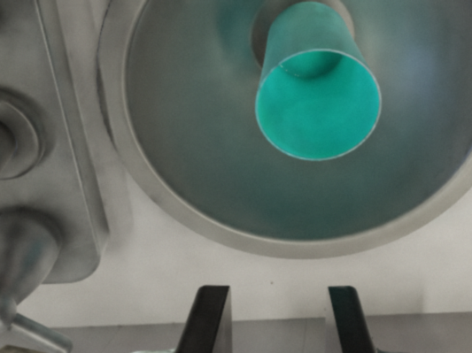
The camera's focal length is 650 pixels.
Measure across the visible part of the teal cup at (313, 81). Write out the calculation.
True span ≈ 4.7 cm
Opposite edges: (256, 114), (362, 55)
Span in the image = sqrt((362 - 256)^2 + (114 - 55)^2) = 121 px
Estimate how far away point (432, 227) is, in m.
0.295
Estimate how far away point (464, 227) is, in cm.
29.5
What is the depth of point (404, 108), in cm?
30.6
